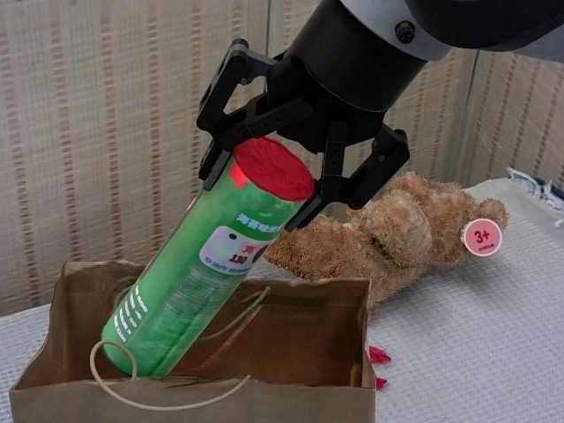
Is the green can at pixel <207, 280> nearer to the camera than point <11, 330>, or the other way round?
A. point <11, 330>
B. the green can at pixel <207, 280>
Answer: B
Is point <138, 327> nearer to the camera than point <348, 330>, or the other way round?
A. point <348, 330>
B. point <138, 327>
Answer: B
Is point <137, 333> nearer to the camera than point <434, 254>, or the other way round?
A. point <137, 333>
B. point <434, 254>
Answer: A
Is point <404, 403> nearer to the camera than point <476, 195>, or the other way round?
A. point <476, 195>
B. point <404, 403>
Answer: B
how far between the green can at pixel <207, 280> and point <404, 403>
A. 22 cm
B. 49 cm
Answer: B
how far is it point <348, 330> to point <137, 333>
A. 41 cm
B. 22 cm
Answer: B
